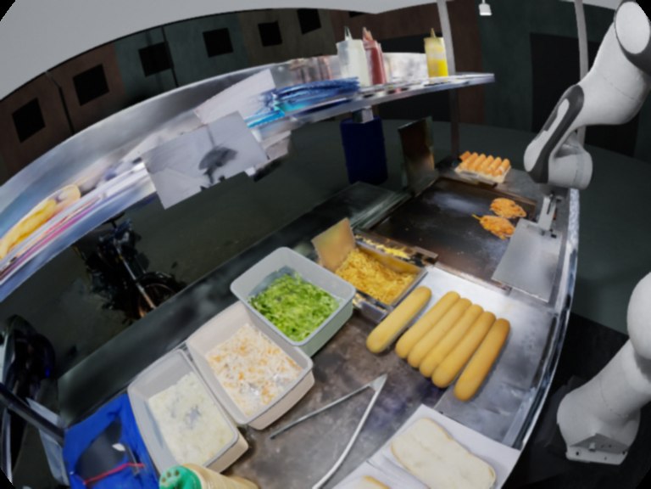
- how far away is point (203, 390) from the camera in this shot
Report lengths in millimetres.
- Its depth is about 538 millimeters.
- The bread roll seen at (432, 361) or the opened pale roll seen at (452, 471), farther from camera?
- The bread roll lies farther out.
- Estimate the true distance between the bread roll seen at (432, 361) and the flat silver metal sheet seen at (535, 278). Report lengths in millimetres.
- Just about 306 millimeters.
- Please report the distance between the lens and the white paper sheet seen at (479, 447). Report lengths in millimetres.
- 332 millimeters.
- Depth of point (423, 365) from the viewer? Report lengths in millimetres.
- 477 millimeters, roughly.
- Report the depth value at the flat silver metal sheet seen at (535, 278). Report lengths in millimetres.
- It's 486 millimeters away.
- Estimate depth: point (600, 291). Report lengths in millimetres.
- 1231 millimeters.
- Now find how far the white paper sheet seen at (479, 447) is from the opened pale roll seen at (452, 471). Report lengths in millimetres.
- It comes to 72 millimeters.
